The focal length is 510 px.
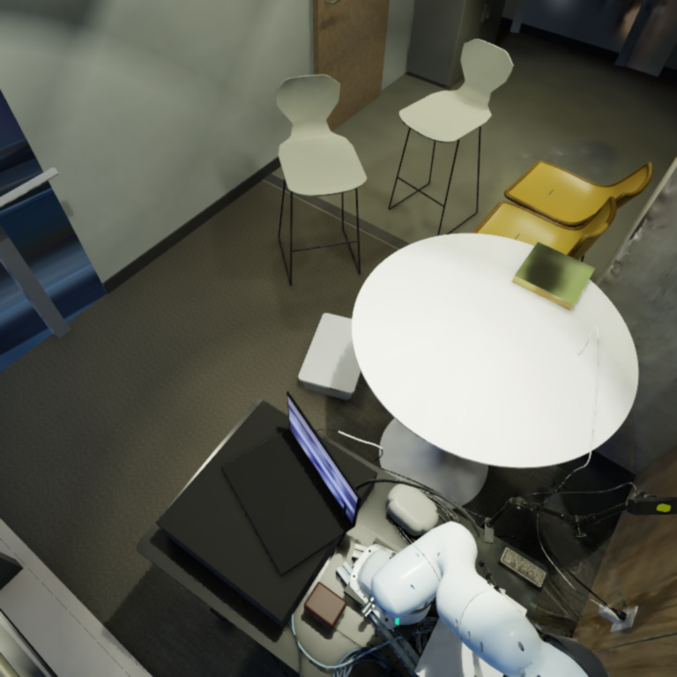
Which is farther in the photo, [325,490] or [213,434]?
[213,434]

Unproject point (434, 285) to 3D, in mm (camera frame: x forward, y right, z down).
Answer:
(1760, 332, -185)

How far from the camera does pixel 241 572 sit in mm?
1341

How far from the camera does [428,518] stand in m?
1.475

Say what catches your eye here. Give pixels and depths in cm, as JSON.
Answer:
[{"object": "green book", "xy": [548, 283], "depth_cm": 173.4}, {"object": "yellow chair", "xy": [621, 199], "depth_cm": 220.8}, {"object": "white box", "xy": [333, 357], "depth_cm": 267.7}, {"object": "black box", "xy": [207, 535], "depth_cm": 139.3}, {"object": "laptop", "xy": [304, 488], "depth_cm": 146.6}]

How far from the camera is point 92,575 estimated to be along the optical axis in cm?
217.0

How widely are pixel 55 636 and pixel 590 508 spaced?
237.3cm

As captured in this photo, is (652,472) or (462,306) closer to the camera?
(462,306)

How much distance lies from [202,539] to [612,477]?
2.036 metres

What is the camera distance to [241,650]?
202.3 cm

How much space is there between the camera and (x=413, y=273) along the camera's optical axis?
1788 mm

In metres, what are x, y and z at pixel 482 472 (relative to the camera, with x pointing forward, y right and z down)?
(2.469, 0.701, 0.654)

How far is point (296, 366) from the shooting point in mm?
2818

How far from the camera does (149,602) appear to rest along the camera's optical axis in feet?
6.936

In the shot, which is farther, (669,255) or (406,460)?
(406,460)

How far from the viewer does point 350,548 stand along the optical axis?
4.895 feet

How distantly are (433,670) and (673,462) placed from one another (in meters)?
1.482

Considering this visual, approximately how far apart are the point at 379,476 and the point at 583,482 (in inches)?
53.67
